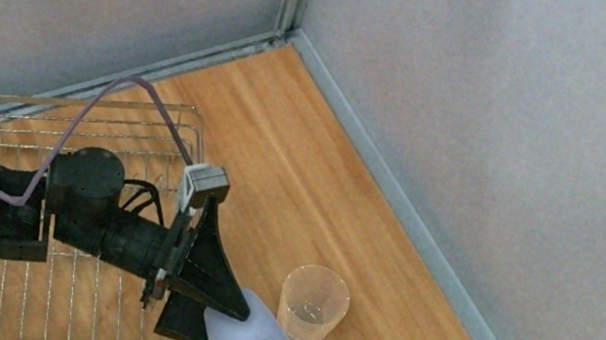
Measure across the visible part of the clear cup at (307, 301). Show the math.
Actual size ≈ 8.3 cm
Edges: (285, 279), (334, 328)
Size in pixels = √((334 - 285)² + (328 - 279)²) = 69 px
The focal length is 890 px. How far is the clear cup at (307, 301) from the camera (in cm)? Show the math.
Depth = focal length · actual size / size in pixels = 890 · 8.3 / 69 = 107.1 cm
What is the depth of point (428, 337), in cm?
118.1
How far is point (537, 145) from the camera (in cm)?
101.6
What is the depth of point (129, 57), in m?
1.404
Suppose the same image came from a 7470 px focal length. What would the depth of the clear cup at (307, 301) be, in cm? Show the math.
Depth = focal length · actual size / size in pixels = 7470 · 8.3 / 69 = 898.6 cm
